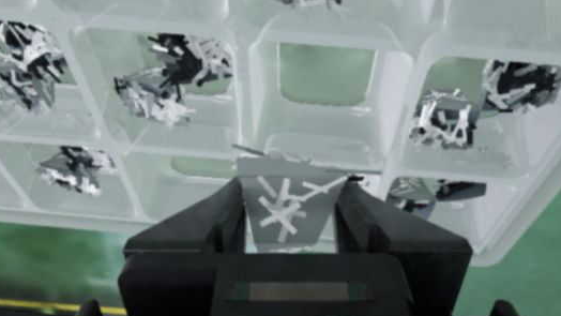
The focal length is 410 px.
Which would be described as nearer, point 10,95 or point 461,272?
point 461,272

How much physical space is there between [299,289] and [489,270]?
1.789 metres

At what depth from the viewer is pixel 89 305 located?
9.2cm

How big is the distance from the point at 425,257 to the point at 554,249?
168.6cm

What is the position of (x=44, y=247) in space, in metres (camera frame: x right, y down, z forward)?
(-1.033, 0.394, 1.805)

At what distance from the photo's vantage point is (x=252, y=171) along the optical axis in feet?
0.511

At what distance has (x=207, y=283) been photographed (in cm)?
10.2

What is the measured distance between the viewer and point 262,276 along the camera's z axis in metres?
0.097

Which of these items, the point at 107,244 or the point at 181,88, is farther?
the point at 107,244

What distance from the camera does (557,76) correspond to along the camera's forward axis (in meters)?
0.264

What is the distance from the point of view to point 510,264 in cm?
157.7

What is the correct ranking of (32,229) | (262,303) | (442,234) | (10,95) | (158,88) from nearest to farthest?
(262,303) → (442,234) → (158,88) → (10,95) → (32,229)

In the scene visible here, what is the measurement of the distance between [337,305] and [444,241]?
3.6cm

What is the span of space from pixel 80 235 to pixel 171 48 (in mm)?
1650

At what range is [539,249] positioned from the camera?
1481 millimetres

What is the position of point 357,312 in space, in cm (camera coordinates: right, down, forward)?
(1.6, 3.3, 8.9)

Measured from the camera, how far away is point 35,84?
0.997 feet

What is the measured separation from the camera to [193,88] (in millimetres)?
284

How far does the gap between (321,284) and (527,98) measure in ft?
0.791

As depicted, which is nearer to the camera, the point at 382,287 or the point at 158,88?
the point at 382,287

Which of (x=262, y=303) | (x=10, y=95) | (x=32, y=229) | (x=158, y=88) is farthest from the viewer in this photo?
(x=32, y=229)

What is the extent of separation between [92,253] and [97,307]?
1919mm

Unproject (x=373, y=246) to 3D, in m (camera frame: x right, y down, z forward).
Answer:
(0.027, 0.026, 0.120)
